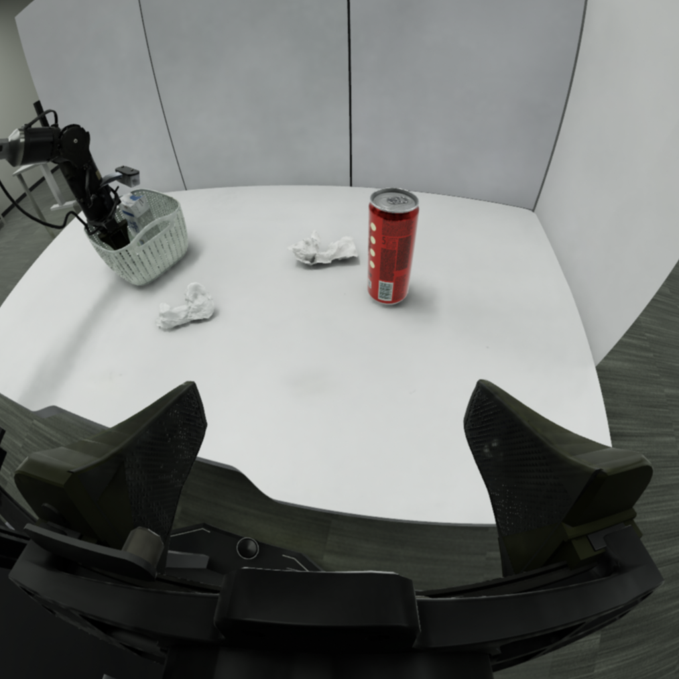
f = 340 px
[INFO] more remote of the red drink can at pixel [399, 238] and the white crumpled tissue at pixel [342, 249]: The white crumpled tissue
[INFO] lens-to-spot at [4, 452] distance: 0.320 m
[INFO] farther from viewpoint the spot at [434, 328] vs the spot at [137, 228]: The spot at [137, 228]
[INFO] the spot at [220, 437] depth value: 0.344 m
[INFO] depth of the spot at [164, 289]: 0.492 m
